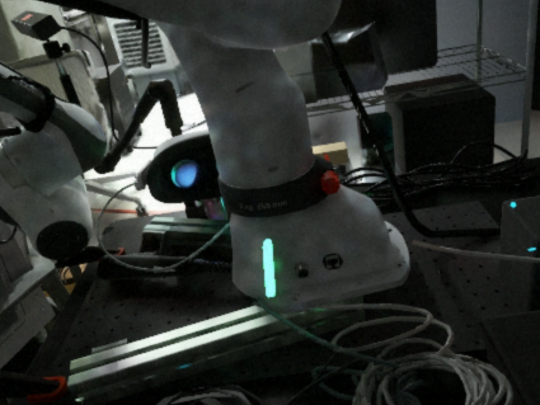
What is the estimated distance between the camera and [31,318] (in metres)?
1.086

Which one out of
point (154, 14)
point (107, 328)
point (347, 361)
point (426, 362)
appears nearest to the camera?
point (154, 14)

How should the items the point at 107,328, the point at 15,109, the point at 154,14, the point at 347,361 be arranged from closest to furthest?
the point at 154,14, the point at 347,361, the point at 15,109, the point at 107,328

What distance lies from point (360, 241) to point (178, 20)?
11.77 inches

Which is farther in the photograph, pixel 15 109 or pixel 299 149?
pixel 15 109

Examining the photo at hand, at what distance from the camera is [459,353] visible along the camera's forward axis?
0.529 metres

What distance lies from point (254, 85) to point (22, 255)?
774mm

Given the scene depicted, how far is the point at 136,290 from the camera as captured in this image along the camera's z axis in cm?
72.9

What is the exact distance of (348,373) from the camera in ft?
1.695

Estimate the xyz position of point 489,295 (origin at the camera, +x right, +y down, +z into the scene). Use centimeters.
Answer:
(26.1, 11.0, 59.5)

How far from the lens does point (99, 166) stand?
950 mm

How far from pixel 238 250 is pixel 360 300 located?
153 millimetres

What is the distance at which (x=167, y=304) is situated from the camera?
0.688 metres

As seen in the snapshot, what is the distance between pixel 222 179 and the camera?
566mm

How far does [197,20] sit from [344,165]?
1.841 meters

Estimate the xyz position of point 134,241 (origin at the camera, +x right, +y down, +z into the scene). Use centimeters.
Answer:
(-23.4, 6.8, 87.8)

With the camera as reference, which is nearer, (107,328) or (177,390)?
(177,390)

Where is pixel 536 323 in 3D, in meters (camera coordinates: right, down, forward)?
(0.276, 0.125, 0.517)

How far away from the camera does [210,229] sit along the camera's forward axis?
2.519 ft

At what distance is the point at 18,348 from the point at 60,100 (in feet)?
2.076

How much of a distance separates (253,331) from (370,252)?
0.159 m

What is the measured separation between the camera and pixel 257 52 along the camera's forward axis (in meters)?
0.546

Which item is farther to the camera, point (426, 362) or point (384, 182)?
point (384, 182)
